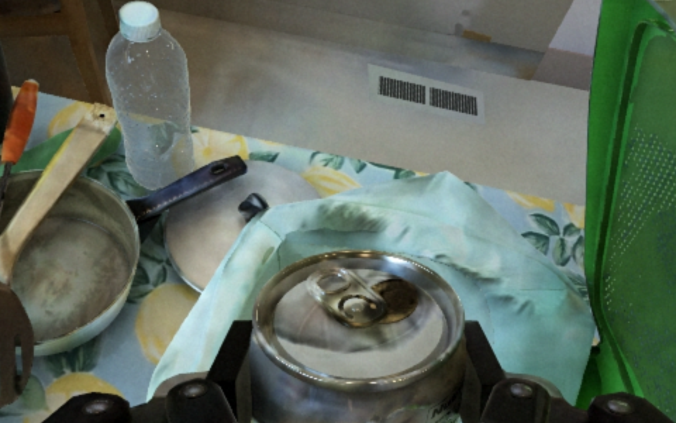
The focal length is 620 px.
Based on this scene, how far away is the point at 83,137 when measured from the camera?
552 millimetres

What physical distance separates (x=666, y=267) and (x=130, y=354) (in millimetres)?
413

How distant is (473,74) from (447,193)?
1612mm

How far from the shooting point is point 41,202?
20.20 inches

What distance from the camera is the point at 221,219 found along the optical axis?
572 mm

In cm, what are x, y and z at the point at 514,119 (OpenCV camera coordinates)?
(51.2, -26.7, 180.1)

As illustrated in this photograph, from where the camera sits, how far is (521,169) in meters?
1.70

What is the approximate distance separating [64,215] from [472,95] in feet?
4.72

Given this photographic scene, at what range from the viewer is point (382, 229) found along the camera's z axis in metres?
0.35

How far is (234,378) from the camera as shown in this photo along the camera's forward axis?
0.465ft

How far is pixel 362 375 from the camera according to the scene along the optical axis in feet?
0.47

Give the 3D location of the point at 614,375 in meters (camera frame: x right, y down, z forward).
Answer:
(0.138, 0.082, 0.306)

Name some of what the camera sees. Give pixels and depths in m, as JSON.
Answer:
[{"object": "cream utensil", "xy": [75, 152], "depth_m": 0.543}, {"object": "clear plastic bottle", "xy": [157, 68], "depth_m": 0.479}]

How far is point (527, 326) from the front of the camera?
1.045 ft

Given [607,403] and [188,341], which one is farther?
[188,341]

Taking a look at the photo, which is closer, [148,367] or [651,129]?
[651,129]

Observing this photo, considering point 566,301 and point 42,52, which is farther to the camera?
point 42,52

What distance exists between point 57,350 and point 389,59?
152.5 cm
